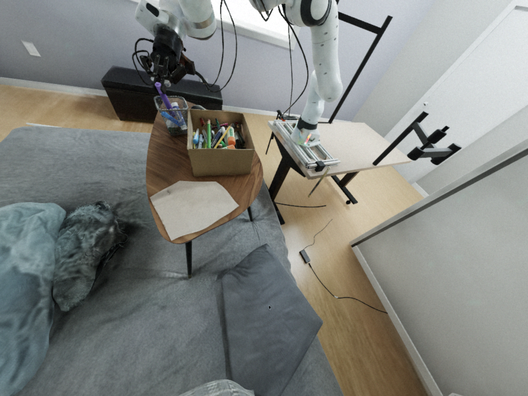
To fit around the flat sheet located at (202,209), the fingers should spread 0.197 m.
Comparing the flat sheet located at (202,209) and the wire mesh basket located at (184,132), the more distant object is the wire mesh basket.
